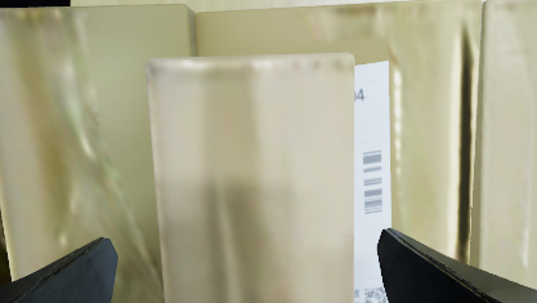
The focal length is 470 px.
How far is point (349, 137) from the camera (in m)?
0.175
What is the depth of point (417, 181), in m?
0.231
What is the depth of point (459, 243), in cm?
23.5
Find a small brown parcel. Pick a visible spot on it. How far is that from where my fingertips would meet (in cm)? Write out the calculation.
Where the fingertips would meet: at (245, 228), depth ≈ 14.5 cm
Small brown parcel: at (283, 197), depth ≈ 17.8 cm
Forward = object depth − fingertip depth = 17.8 − 14.5 = 3.3 cm
Right of the fingertips ≈ 1.2 cm
Down from the fingertips ≈ -1.0 cm
Distance = √(forward² + right² + down²) = √(3.3² + 1.2² + (-1.0)²) = 3.7 cm
